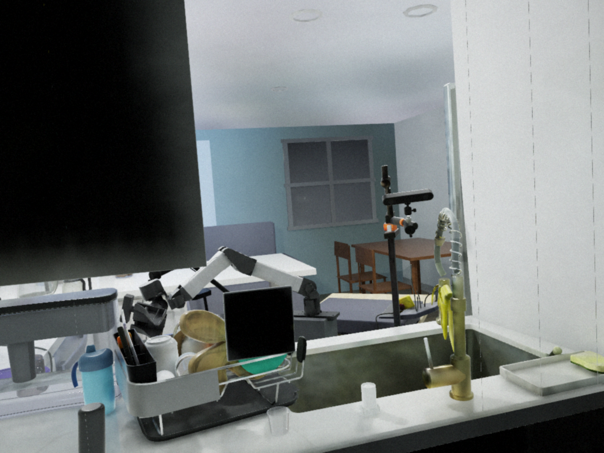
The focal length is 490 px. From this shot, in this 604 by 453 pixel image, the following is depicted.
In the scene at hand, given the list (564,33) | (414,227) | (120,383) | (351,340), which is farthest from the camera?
(414,227)

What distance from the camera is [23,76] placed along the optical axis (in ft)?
2.491

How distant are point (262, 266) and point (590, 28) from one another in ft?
3.913

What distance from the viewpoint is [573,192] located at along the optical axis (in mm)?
1255

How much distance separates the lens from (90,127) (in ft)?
2.585

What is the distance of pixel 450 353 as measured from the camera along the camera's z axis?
1616 mm

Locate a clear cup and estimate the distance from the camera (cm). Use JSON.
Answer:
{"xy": [282, 414], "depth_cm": 99.6}

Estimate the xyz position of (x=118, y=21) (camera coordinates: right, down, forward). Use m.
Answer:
(-0.294, -0.328, 0.792)

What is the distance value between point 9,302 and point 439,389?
3.343 ft

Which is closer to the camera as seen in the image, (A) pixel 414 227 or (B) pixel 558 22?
(B) pixel 558 22

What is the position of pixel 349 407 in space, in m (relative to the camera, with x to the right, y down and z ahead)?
(0.102, 0.391, 1.066)

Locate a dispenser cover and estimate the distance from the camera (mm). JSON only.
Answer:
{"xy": [101, 298], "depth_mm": 1160}

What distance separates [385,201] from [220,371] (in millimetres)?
919

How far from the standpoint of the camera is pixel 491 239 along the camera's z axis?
1562mm

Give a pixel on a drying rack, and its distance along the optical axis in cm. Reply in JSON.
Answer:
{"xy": [199, 416], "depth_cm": 106.5}

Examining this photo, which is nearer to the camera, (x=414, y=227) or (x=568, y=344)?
(x=568, y=344)

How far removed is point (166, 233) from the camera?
2.713 ft

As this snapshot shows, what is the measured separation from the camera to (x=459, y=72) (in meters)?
1.619

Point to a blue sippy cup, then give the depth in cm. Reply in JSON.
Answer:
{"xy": [94, 363], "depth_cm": 109.5}

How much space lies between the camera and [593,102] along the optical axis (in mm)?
1175

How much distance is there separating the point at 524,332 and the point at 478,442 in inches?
21.33
